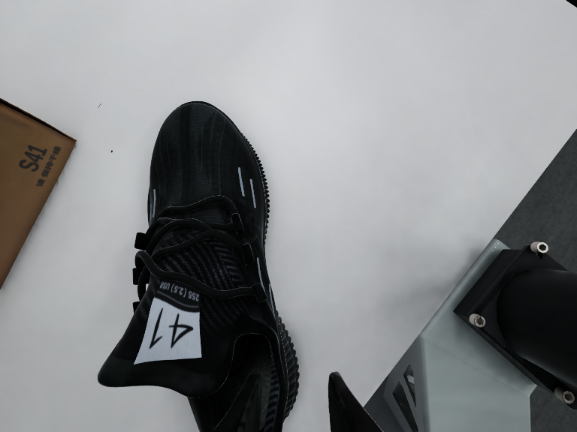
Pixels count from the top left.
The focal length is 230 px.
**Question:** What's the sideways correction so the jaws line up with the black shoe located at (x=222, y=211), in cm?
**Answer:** left: 4.6 centimetres

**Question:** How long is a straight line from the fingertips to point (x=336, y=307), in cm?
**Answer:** 8.9 centimetres

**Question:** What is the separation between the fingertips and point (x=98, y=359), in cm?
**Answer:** 18.6 centimetres

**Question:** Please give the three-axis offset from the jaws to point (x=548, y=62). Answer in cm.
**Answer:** right: 25.8 centimetres, up: 24.0 centimetres, forward: 12.1 centimetres

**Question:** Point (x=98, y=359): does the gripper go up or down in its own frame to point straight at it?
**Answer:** down

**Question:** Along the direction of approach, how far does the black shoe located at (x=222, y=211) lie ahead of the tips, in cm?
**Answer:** 3.0 centimetres

